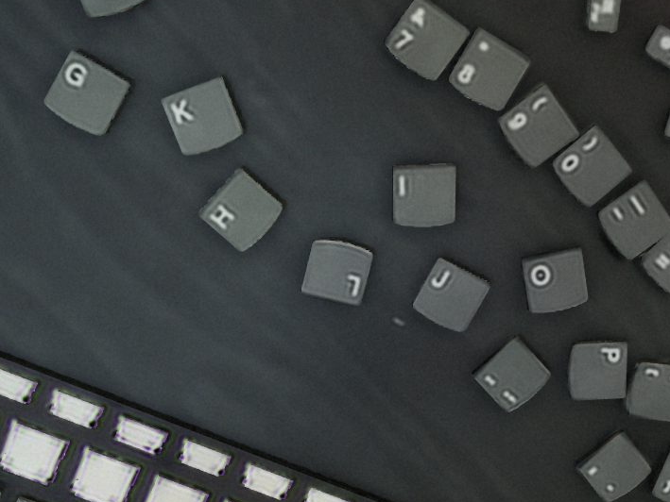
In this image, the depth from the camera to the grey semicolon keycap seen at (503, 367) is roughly 21 centimeters.
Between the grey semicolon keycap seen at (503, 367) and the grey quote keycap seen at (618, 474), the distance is 4 centimeters.
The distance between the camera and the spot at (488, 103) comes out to 20 centimeters.
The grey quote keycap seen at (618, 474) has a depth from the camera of 22 centimeters.
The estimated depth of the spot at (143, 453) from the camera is 21 centimeters.
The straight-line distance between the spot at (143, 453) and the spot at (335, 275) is 7 centimeters.
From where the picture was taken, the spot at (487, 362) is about 21 centimeters away.
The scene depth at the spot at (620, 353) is 21 centimeters.
